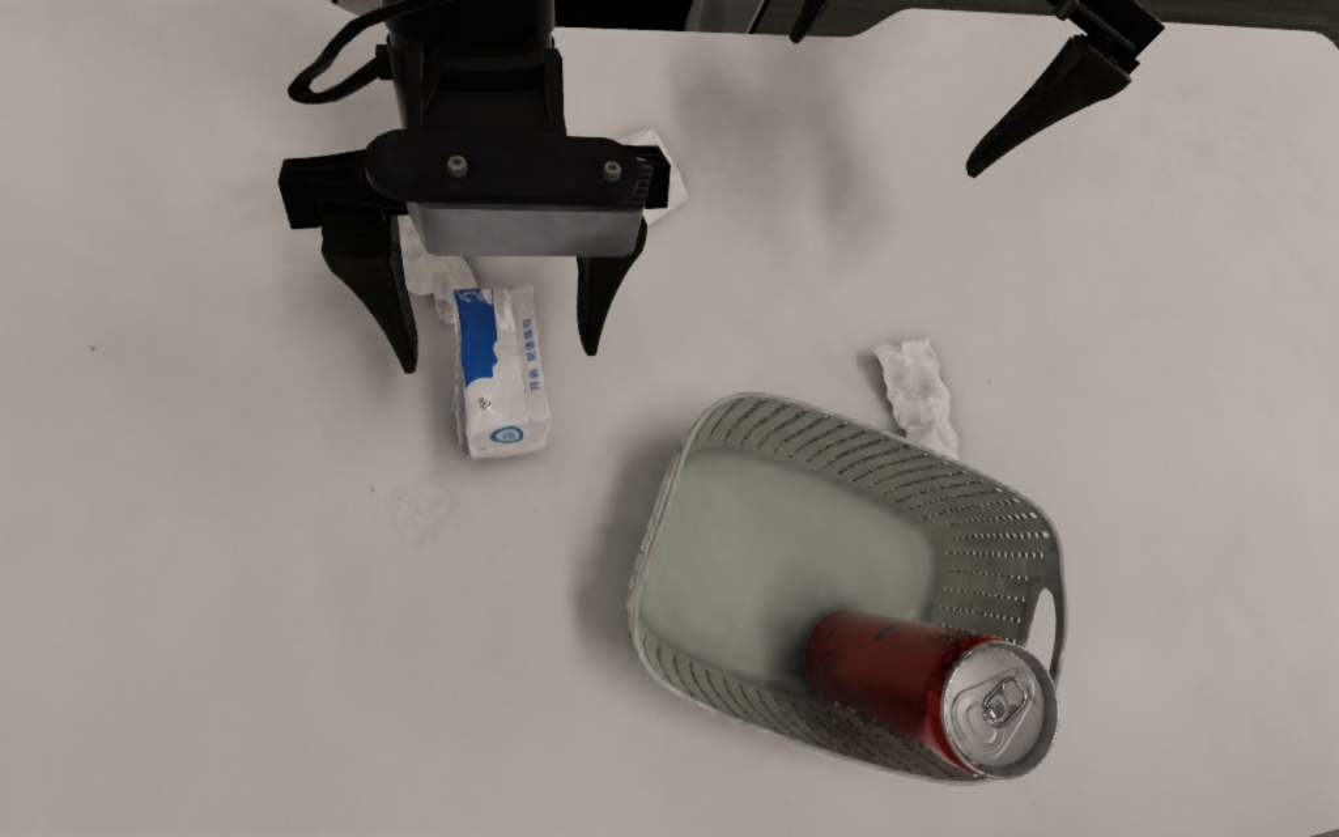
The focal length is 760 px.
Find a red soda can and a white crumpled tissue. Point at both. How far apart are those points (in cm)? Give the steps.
Red soda can: at (888, 688), depth ≈ 34.4 cm
White crumpled tissue: at (922, 390), depth ≈ 48.5 cm
Gap in the image plane ≈ 15.4 cm
Depth gap = 48.5 − 34.4 = 14.1 cm
Total distance = √(gap in the image plane² + depth gap²) = √(15.4² + 14.1²) = 20.9 cm
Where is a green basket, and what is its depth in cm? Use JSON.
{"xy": [749, 568], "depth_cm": 44.6}
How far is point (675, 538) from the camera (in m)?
0.44
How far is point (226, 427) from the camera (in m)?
0.40
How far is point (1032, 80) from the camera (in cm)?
55.3
